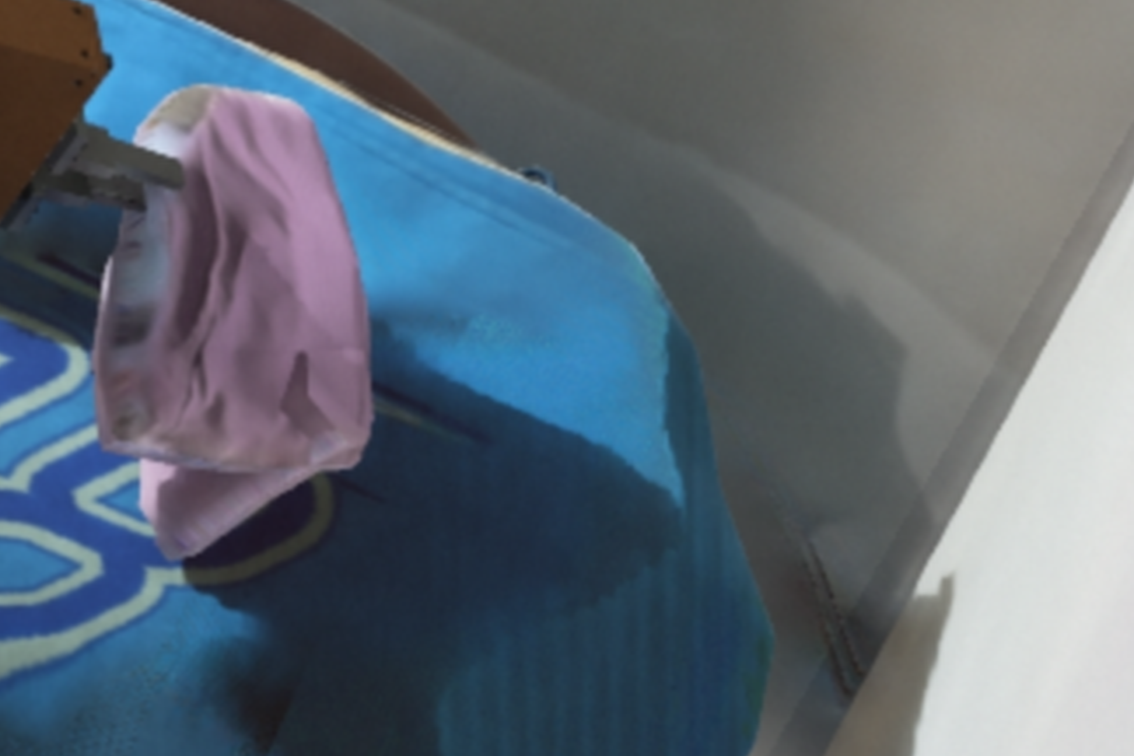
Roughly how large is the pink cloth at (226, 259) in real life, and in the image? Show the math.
Physical size ≈ 21.3 cm
Endpoints: (220, 88), (237, 524)
Apparent size = √((237 - 220)² + (524 - 88)²) = 436 px
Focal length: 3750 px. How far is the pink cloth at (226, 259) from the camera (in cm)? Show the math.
Depth = focal length · physical size / apparent size = 3750 · 21.3 / 436 = 183.2 cm
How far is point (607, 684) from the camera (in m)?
1.888
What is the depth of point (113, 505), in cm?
186.2
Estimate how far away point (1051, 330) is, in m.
2.147
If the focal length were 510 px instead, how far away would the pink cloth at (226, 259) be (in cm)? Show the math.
Depth = focal length · physical size / apparent size = 510 · 21.3 / 436 = 24.9 cm
